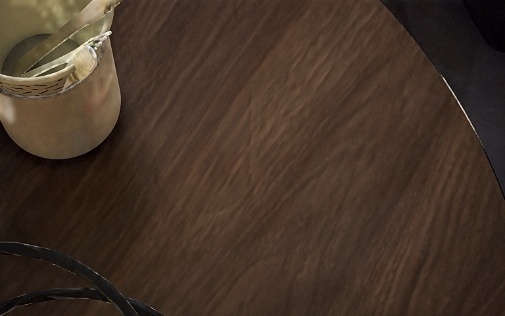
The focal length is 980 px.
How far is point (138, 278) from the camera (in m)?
0.61
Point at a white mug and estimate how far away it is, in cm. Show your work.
Location: (54, 126)
Edges: (9, 136), (118, 83)
Span in pixels = sqrt((118 - 9)^2 + (136 - 83)^2) = 121 px
True span: about 7.6 cm
Depth = focal length * true span / span in pixels = 980 * 7.6 / 121 = 61.6 cm
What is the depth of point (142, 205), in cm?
63.1
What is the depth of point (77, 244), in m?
0.62
